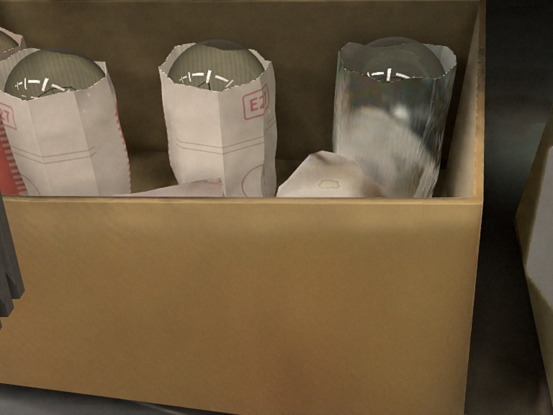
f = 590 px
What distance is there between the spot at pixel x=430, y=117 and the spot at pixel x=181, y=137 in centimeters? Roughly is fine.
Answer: 11 cm
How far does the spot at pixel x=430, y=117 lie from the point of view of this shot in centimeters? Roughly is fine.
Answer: 25 cm
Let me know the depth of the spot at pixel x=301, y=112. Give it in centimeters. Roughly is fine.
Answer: 33 cm
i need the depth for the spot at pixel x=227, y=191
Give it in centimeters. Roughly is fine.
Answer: 27 cm
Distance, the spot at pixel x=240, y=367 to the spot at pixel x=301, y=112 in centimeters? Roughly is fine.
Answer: 17 cm
